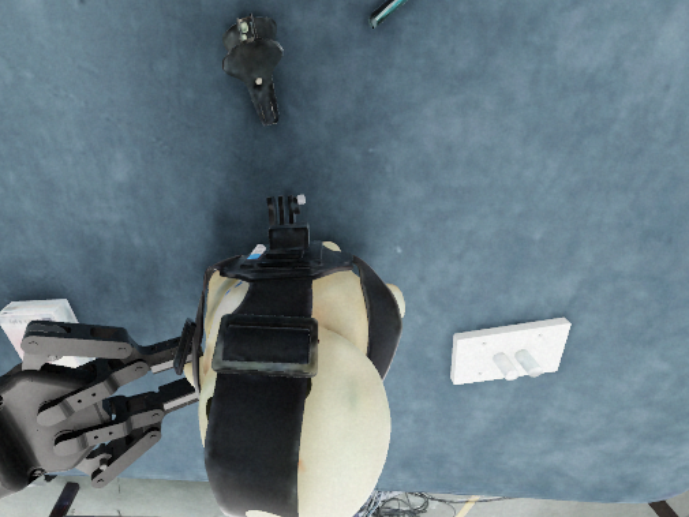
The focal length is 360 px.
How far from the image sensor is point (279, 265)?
21.5 cm

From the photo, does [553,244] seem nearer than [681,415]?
Yes

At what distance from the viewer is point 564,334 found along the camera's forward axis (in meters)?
0.361

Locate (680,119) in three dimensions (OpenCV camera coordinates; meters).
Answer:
(0.218, -0.087, 0.299)

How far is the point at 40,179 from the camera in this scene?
23.9 centimetres

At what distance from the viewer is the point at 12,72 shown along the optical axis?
213 mm

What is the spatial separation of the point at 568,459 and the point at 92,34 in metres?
0.638

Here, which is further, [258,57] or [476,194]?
[476,194]

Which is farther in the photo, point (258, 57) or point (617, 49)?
point (617, 49)

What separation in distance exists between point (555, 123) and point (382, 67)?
126 mm

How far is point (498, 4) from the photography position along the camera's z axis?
25.0 cm

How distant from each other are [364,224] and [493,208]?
0.098 meters

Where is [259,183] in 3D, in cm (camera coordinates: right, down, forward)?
(-6.7, -5.3, 26.8)

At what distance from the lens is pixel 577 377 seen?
40.5cm

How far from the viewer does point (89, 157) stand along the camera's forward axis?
240 millimetres

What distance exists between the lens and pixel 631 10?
0.867ft

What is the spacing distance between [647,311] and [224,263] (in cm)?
38.4
